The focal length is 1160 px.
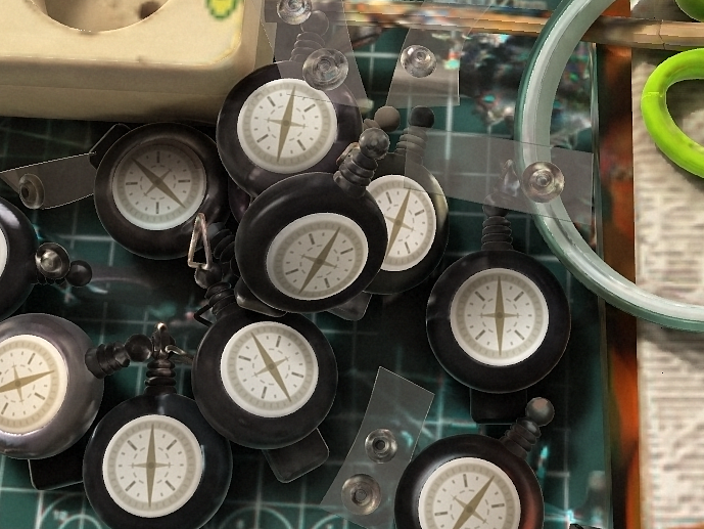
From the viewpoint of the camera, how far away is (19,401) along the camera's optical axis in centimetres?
25.9

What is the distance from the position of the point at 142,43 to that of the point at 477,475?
117 millimetres

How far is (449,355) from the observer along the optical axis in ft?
0.842

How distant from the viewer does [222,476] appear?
0.255 meters

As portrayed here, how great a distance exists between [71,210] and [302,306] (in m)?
0.072

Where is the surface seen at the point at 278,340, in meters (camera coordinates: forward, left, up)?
(0.259, 0.016, -0.017)

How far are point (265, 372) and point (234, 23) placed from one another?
7.6 cm

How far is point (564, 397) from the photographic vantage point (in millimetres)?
269

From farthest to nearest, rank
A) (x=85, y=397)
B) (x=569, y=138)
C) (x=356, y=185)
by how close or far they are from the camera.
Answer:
1. (x=569, y=138)
2. (x=85, y=397)
3. (x=356, y=185)

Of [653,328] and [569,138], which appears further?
[569,138]

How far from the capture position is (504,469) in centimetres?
25.1

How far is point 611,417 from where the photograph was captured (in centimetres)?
25.6

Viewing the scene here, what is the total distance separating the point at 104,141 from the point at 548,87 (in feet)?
0.352

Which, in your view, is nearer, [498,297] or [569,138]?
[498,297]

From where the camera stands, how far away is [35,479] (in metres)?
0.266

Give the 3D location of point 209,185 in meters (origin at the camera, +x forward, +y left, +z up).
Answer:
(0.269, 0.033, 0.018)

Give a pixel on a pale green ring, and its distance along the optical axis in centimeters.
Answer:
[562,241], 25.1 centimeters

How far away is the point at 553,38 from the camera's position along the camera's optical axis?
0.252 metres

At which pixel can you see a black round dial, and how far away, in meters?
(469,508), 0.248 meters
